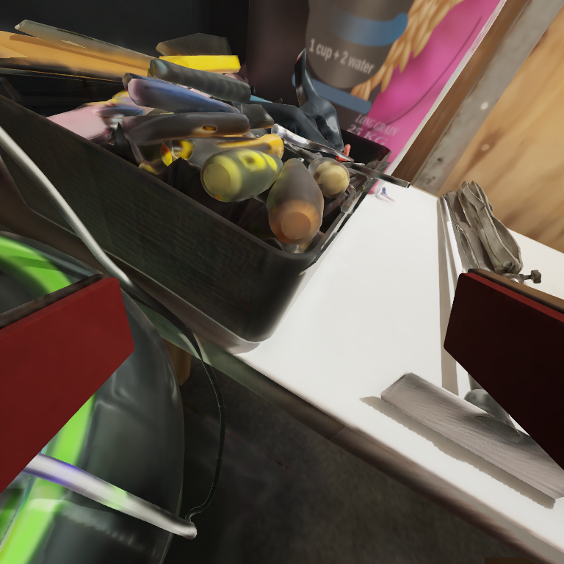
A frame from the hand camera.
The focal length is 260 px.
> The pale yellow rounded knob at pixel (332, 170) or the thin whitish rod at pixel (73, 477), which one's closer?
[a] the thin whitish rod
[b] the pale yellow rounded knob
a
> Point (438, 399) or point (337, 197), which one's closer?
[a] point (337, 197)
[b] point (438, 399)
b
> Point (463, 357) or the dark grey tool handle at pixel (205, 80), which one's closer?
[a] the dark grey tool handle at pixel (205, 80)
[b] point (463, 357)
b
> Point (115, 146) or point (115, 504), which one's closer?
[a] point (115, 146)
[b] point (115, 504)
b
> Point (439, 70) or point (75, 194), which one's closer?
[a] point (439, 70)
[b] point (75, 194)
b
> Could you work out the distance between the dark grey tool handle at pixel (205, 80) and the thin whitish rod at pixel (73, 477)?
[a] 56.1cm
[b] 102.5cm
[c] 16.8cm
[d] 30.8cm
d
